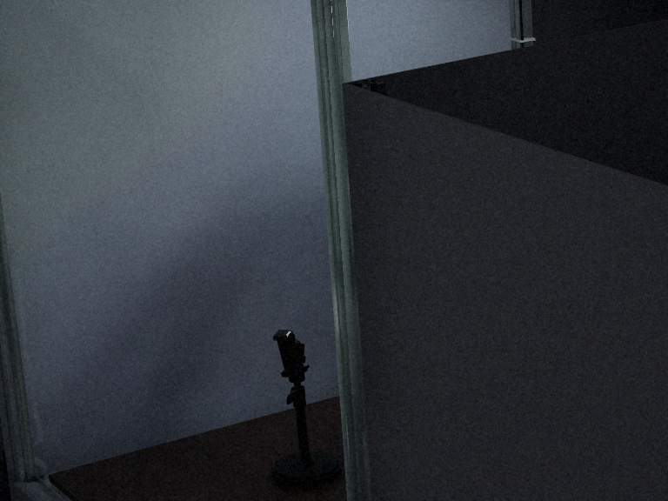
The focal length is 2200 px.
Give me the direct distance from point 505,288 to point 104,382. (in centimeters) Just the number.
173

What's the length of the vector from the black round base stand at 320,465 to point 382,285? (in centimeters) Just the number.
125

What's the z-distance of the black round base stand at 320,465 from the camera? (in centimeters) Just the number.
356

